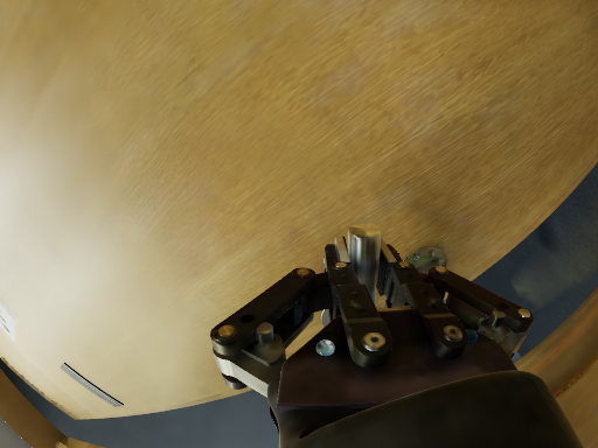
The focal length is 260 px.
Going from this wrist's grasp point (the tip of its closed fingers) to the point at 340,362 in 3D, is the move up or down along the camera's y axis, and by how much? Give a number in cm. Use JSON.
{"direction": "down", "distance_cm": 2.2}

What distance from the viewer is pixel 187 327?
23.6 centimetres

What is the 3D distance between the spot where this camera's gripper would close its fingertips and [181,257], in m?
0.139

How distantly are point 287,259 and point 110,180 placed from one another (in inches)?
6.21

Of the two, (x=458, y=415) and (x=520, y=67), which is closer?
(x=458, y=415)

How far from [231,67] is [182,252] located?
14.4 cm

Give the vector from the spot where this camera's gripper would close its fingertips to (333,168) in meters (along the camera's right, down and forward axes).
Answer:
(-0.015, -0.055, 0.003)

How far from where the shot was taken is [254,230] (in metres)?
0.188

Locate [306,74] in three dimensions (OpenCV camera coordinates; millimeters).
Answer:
(5, -92, 141)

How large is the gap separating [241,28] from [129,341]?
0.348m

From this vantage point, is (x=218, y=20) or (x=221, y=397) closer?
(x=218, y=20)

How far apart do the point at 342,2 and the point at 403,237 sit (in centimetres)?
17.6

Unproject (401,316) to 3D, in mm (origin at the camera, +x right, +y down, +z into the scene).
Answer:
(37, 33, 84)

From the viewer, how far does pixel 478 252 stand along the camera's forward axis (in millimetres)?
205

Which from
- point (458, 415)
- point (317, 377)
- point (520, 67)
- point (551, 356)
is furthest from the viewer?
point (520, 67)

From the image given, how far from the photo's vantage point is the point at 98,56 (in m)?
0.121

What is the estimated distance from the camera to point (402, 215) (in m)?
0.185

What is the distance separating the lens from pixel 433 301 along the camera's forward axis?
0.273 feet

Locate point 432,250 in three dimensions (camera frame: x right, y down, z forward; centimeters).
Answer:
(11.3, 2.2, 19.8)

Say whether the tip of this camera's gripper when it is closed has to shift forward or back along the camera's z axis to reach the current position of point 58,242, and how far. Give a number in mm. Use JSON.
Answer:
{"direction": "forward", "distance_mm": 23}

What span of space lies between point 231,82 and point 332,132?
0.072 metres

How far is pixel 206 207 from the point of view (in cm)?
17.8

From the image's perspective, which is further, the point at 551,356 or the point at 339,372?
the point at 551,356

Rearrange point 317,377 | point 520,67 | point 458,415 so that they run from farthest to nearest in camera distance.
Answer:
1. point 520,67
2. point 317,377
3. point 458,415

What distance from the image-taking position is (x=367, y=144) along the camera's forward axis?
0.161m

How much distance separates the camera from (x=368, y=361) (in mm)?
60

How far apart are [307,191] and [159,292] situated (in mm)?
168
